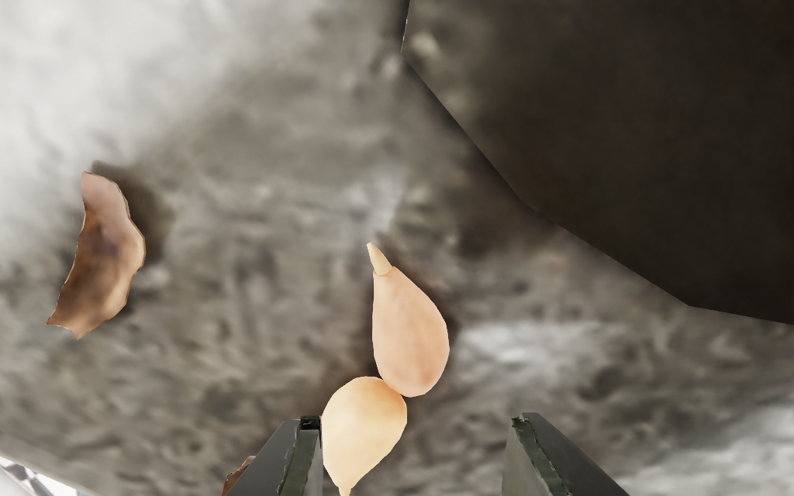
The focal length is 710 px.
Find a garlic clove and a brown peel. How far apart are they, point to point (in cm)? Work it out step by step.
Garlic clove: pixel (361, 404), depth ≈ 12.0 cm
Brown peel: pixel (99, 258), depth ≈ 11.4 cm
Offset across the image ≈ 4.9 cm
Depth offset = 12.0 - 11.4 = 0.6 cm
Straight-line distance = √(offset across the image² + depth offset²) = √(4.9² + 0.6²) = 4.9 cm
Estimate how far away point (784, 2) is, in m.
0.10
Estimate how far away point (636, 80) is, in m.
0.10
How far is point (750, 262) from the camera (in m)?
0.12
